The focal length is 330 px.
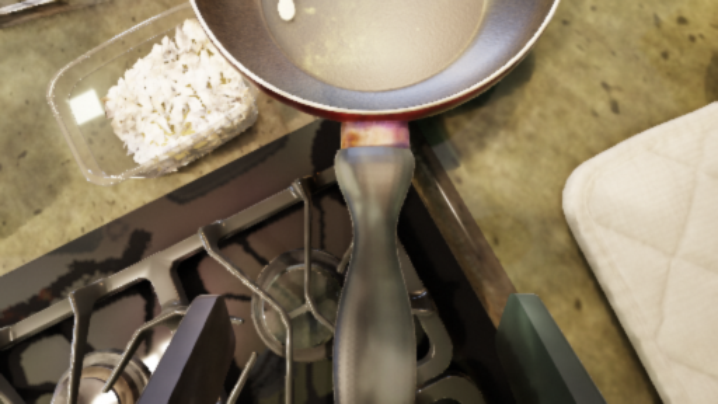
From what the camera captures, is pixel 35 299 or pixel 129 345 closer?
pixel 129 345

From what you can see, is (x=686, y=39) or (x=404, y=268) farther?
(x=404, y=268)

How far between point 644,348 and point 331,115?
0.644 ft

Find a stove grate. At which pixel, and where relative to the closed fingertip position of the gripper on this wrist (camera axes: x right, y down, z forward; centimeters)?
[219, 230], offset (-14.0, 0.2, 23.1)

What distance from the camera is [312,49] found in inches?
7.84

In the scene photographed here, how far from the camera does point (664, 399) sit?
166 mm

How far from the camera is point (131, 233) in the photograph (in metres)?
0.361

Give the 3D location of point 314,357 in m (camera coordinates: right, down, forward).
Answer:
(-0.045, 0.157, 0.333)

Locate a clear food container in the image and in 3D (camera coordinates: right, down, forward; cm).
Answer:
[84, 122], at (-28.1, -8.1, 33.6)

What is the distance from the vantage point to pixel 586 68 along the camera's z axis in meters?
0.199

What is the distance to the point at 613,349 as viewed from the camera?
176 mm

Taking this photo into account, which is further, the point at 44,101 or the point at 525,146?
the point at 44,101

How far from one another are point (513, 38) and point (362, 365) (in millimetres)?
184

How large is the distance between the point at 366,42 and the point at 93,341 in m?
0.402

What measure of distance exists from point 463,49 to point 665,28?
0.127m

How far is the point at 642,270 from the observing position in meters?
0.173

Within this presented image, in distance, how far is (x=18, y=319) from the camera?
13.81 inches

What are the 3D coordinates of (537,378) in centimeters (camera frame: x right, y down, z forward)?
(3.8, 3.8, 7.0)

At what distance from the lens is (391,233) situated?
0.141 metres
